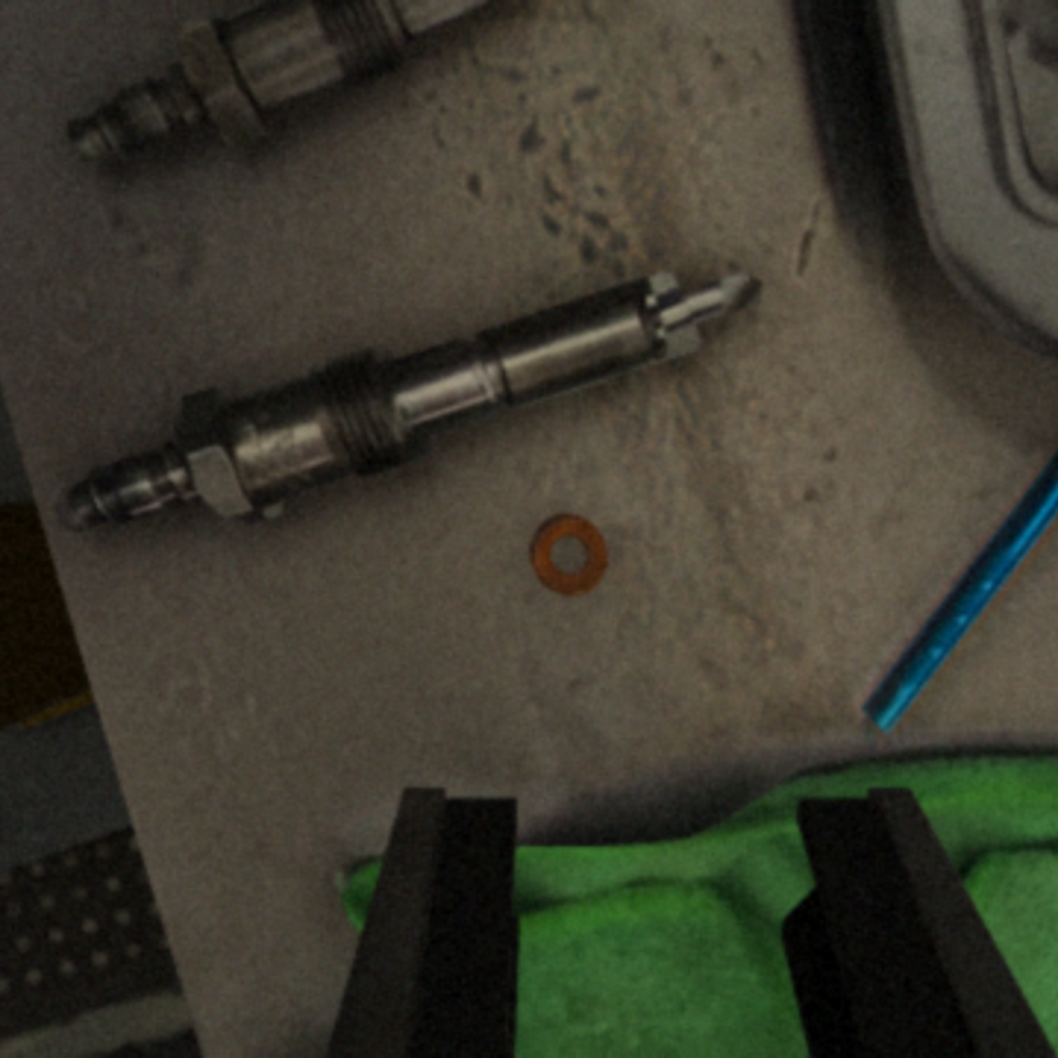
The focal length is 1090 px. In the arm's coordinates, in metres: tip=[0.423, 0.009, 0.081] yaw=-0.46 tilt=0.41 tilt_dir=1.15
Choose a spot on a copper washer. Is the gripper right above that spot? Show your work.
Copper washer: pixel (553, 574)
Spot straight below the gripper: (617, 691)
Error right in the picture: about -0.012 m
Error up in the picture: about 0.023 m
Picture right, in the arm's axes = (cos(yaw), sin(yaw)) = (cos(-0.46), sin(-0.46)) = (0.896, -0.444)
Picture up, in the arm's axes = (-sin(yaw), cos(yaw)) = (0.444, 0.896)
Move = error right * picture right + error up * picture up = -0.012 * (0.896, -0.444) + 0.023 * (0.444, 0.896) = (-0.001, 0.026) m
New position = tip + move = (0.423, 0.009) + (-0.001, 0.026) = (0.422, 0.035) m
Distance to move = sqrt((-0.001)^2 + 0.026^2) = 0.026 m
Lined up (within 0.02 m)? 0.026 >= 0.02, so no
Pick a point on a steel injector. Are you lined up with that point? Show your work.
Steel injector: pixel (307, 415)
Spot straight below the gripper: (617, 691)
Error right in the picture: about -0.057 m
Error up in the picture: about 0.053 m
Picture right, in the arm's axes = (cos(yaw), sin(yaw)) = (cos(-0.46), sin(-0.46)) = (0.896, -0.444)
Picture up, in the arm's axes = (-sin(yaw), cos(yaw)) = (0.444, 0.896)
Move = error right * picture right + error up * picture up = -0.057 * (0.896, -0.444) + 0.053 * (0.444, 0.896) = (-0.028, 0.073) m
New position = tip + move = (0.423, 0.009) + (-0.028, 0.073) = (0.395, 0.082) m
Distance to move = sqrt((-0.028)^2 + 0.073^2) = 0.078 m
Lined up (within 0.02 m)? 0.078 >= 0.02, so no
